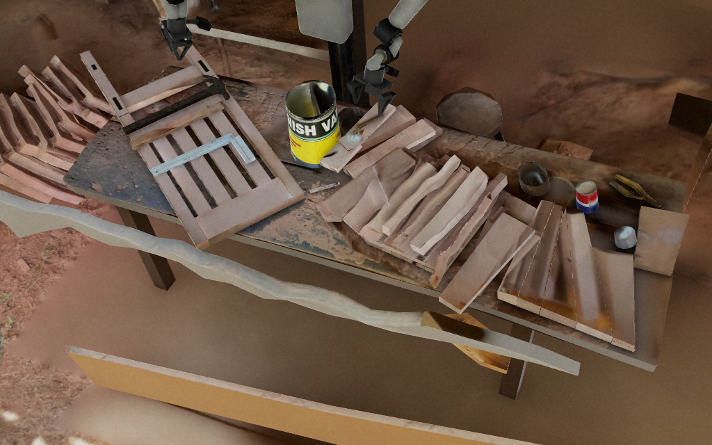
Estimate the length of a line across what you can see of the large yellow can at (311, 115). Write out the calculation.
Real size ≈ 26.3 cm
Endpoints: (307, 80), (319, 167)
Size in pixels = sqrt((319 - 307)^2 + (167 - 80)^2) = 88 px
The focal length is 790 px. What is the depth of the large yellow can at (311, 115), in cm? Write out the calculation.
Depth = focal length * real size / size in pixels = 790 * 26.3 / 88 = 236.1 cm
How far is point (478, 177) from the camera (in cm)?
223.7
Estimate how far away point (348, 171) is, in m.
2.328
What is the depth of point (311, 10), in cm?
249.2
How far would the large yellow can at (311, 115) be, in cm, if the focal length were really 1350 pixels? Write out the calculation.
Depth = focal length * real size / size in pixels = 1350 * 26.3 / 88 = 403.5 cm
